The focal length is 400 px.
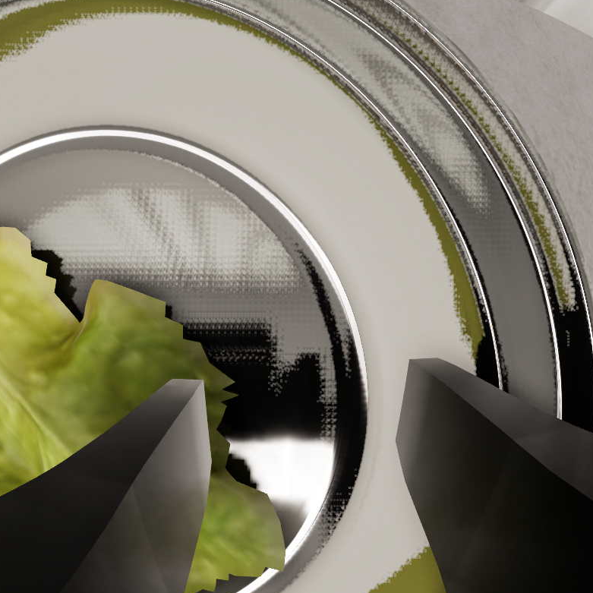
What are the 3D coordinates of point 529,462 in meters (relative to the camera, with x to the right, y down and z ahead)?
(0.026, 0.019, 0.037)

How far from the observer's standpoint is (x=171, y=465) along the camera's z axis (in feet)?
0.16

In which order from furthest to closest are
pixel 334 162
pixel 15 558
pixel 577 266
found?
pixel 334 162 → pixel 577 266 → pixel 15 558

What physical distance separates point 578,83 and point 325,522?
372mm

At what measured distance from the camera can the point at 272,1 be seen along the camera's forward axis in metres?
0.07

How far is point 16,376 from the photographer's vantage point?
4.09 inches

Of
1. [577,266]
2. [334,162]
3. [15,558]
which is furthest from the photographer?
[334,162]

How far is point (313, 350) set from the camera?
13.4 centimetres

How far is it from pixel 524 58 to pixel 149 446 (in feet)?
1.15

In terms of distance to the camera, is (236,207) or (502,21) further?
(502,21)

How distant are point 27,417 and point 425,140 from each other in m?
0.14

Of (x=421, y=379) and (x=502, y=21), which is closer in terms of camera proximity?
(x=421, y=379)

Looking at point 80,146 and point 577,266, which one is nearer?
point 577,266

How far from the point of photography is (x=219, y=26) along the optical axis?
75mm

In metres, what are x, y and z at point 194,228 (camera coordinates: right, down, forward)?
(-0.035, -0.023, 0.133)

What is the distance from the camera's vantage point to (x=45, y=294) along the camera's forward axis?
114mm

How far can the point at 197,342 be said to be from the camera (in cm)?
12.5

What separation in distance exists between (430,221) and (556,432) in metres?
0.05

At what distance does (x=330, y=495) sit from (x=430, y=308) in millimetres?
79

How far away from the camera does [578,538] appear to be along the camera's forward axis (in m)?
0.03

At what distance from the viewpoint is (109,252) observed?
128mm

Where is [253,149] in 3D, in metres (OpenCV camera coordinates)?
(-0.013, -0.046, 0.120)

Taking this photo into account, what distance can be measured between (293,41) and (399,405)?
0.10 m
